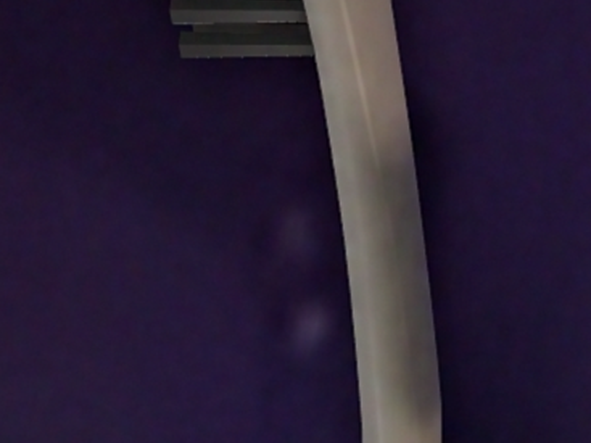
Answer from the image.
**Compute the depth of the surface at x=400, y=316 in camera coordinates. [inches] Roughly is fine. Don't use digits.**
four inches

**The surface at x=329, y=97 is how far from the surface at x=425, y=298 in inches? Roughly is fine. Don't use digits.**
one inch

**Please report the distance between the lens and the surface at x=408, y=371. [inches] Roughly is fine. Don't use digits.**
four inches

